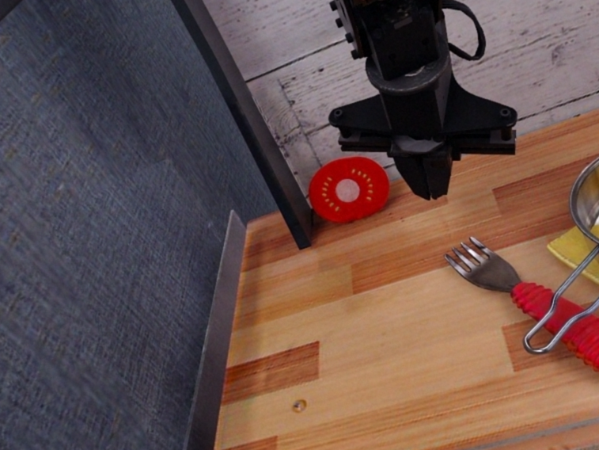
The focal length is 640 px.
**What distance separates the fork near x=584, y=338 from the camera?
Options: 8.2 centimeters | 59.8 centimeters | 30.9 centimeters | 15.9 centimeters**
30.9 centimeters

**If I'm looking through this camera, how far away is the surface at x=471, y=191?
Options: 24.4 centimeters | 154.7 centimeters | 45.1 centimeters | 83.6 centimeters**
45.1 centimeters

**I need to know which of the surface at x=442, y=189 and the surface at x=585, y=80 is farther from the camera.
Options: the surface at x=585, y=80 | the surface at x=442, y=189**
the surface at x=585, y=80

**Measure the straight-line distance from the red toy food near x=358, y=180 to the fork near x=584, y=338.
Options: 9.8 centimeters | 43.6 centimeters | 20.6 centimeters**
20.6 centimeters

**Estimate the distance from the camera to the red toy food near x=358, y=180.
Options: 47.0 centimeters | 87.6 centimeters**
47.0 centimeters

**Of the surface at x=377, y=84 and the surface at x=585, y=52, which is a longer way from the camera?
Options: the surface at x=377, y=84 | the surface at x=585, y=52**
the surface at x=585, y=52

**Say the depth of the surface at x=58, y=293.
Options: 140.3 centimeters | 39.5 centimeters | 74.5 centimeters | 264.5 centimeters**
39.5 centimeters

